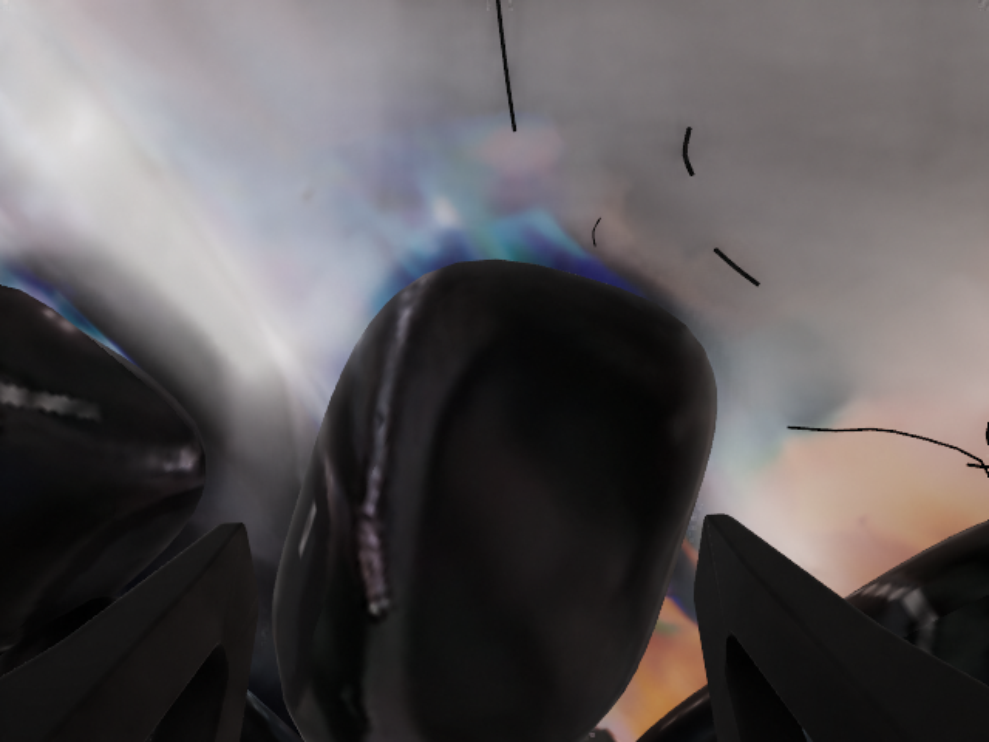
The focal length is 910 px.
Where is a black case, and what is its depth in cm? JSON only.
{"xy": [544, 547], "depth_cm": 17.9}
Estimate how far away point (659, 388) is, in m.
0.170
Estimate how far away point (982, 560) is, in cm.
19.1
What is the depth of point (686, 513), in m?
0.203
